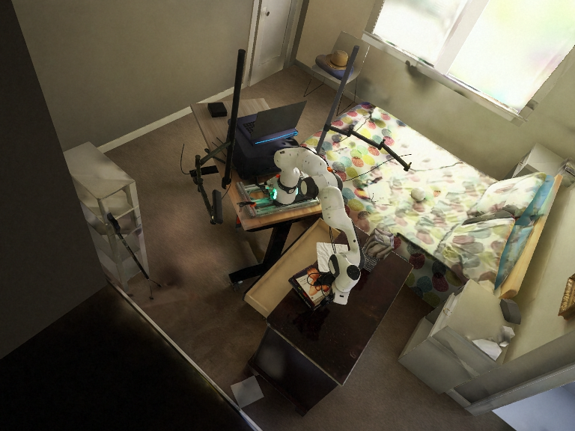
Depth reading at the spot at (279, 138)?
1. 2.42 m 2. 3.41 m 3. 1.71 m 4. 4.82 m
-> 1
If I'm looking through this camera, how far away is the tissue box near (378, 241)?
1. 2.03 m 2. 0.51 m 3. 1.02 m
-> 1
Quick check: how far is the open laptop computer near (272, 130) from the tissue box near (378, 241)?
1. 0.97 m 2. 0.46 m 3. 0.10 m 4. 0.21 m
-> 1
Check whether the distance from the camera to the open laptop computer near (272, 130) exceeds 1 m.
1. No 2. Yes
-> 2
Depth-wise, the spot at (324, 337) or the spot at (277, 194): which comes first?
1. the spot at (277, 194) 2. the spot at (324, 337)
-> 2
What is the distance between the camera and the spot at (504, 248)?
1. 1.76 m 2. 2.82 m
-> 2
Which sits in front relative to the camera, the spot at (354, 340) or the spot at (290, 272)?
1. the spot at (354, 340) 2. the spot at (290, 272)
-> 1
